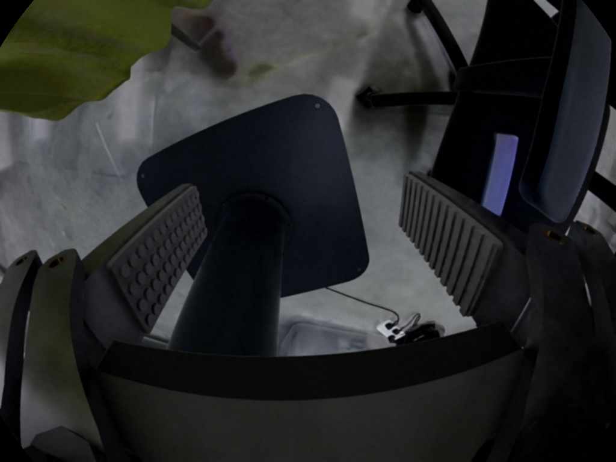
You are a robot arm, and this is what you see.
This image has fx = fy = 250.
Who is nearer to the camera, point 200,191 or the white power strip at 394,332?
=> Closer: point 200,191
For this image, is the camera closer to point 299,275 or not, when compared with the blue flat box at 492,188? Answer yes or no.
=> No
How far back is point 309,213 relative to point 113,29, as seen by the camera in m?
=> Point 309,213 is 0.463 m farther back.
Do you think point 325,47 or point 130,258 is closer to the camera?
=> The nearer one is point 130,258.
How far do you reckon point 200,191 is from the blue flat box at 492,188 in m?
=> They're about 0.611 m apart.
